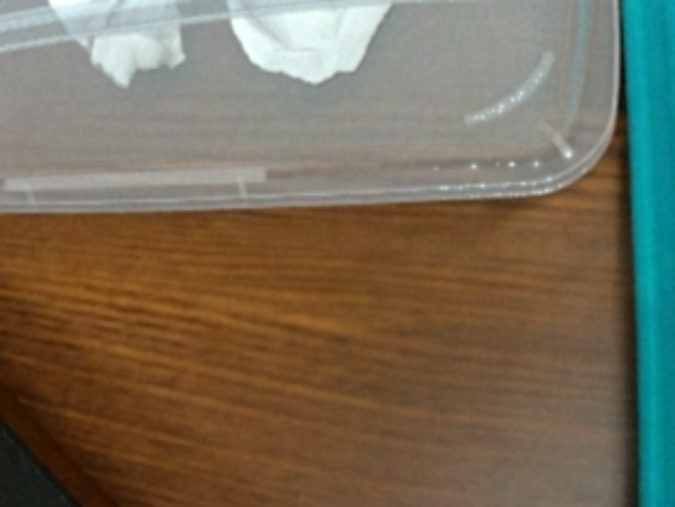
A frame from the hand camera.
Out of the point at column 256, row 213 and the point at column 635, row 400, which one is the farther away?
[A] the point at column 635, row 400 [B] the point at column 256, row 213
B
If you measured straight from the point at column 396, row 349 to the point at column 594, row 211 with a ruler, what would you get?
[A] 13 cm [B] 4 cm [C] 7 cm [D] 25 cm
C
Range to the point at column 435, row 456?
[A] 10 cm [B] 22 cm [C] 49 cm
B
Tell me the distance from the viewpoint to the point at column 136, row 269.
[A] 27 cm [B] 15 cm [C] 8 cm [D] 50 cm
A
